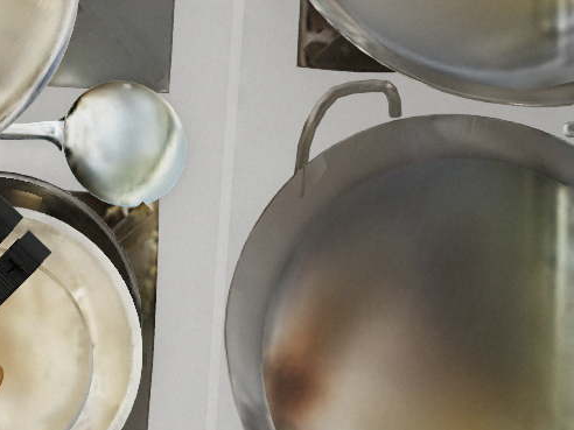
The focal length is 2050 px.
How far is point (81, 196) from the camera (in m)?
1.900
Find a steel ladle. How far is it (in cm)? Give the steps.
Location: (125, 145)
Endpoints: (75, 176), (129, 81)
Span in pixels = sqrt((129 - 75)**2 + (176 - 81)**2) = 109 px
Real span ~ 10.6 cm
Distance = focal length * real span / span in pixels = 2050 * 10.6 / 109 = 199.4 cm
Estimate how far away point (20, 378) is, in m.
1.805
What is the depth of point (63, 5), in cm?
151.8
